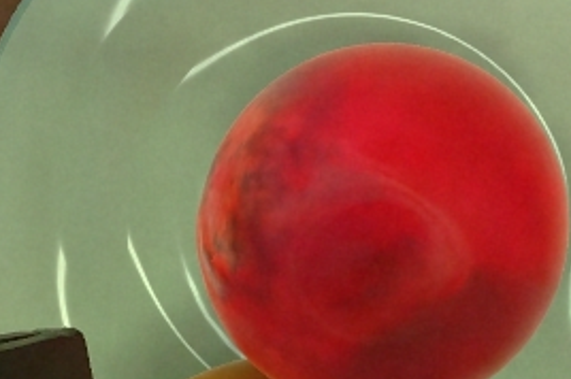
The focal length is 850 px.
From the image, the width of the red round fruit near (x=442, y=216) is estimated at 7cm.
